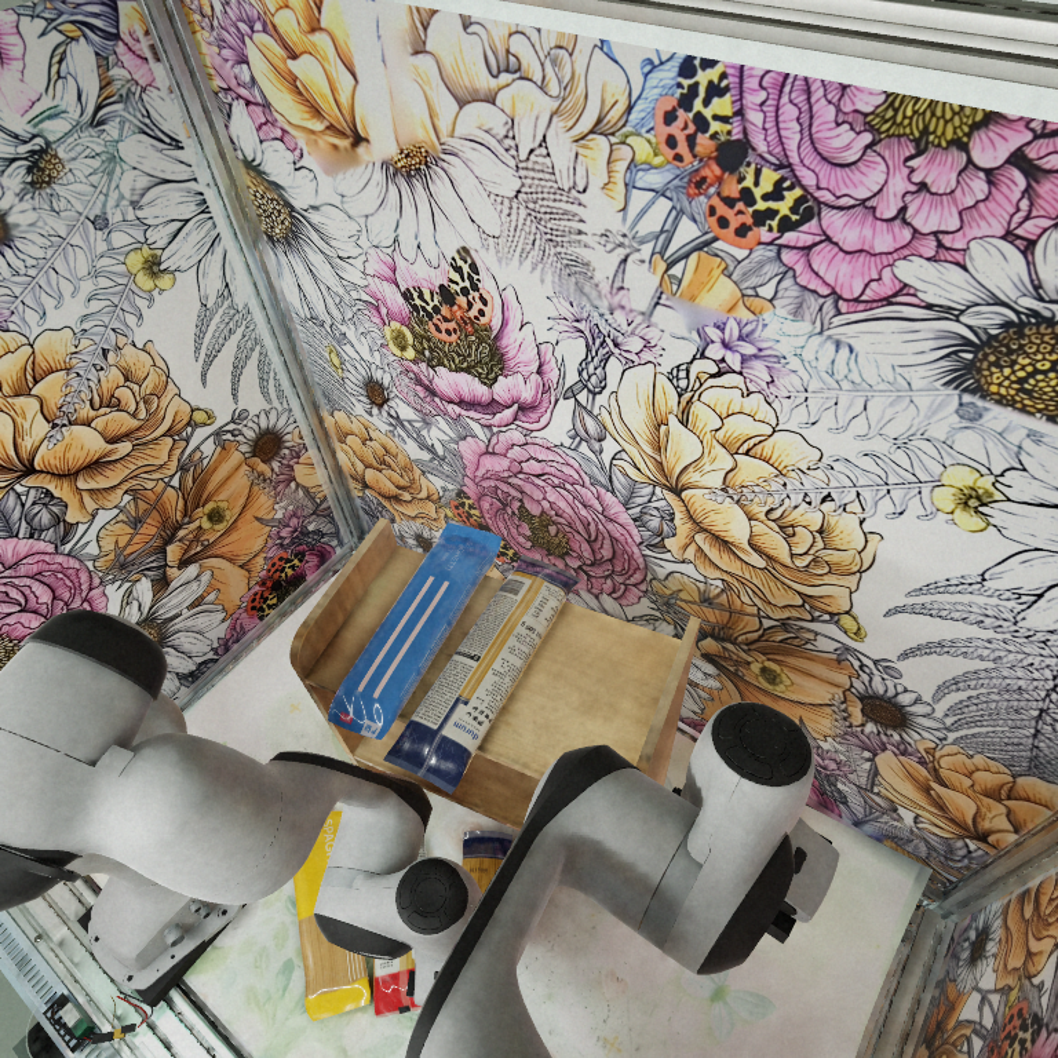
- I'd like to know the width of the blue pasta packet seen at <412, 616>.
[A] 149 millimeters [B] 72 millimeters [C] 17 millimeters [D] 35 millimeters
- B
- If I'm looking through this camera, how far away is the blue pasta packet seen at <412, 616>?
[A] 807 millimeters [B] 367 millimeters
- A
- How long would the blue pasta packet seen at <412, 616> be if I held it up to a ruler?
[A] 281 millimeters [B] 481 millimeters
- A
